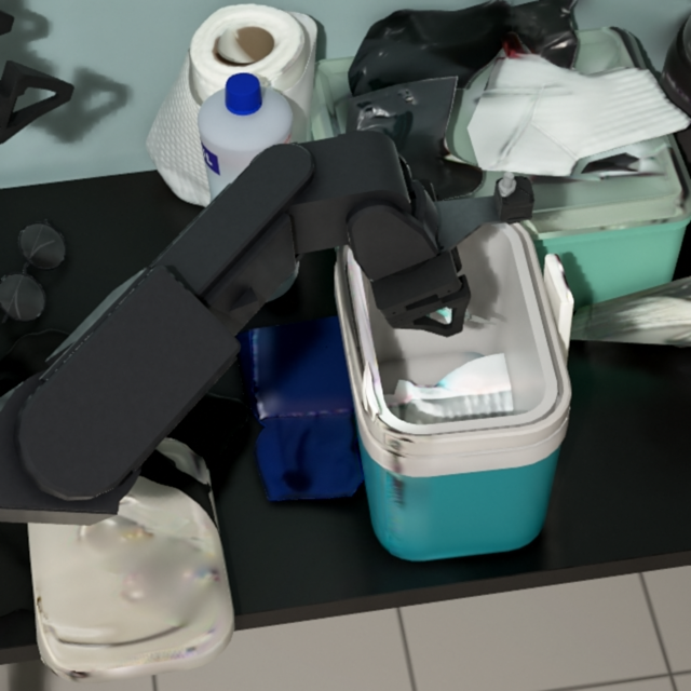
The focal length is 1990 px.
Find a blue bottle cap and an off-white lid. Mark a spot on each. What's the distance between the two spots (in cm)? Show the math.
Blue bottle cap: at (248, 90), depth ≈ 171.6 cm
Off-white lid: at (168, 604), depth ≈ 161.3 cm
Difference in the image plane ≈ 43.4 cm
Depth difference = 171.6 - 161.3 = 10.3 cm
Total distance = √(difference in the image plane² + depth difference²) = √(43.4² + 10.3²) = 44.6 cm
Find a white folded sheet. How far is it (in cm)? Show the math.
Position in the image: (571, 111)
Edges: (476, 108), (686, 127)
Size in pixels = √((686 - 476)² + (127 - 108)²) = 211 px
Real size ≈ 19.3 cm
Depth = focal length × real size / size in pixels = 1990 × 19.3 / 211 = 182.0 cm
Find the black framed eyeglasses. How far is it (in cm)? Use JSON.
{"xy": [48, 252], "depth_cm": 191.2}
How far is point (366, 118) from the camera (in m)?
1.824
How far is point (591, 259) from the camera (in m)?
1.813
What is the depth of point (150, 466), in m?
1.707
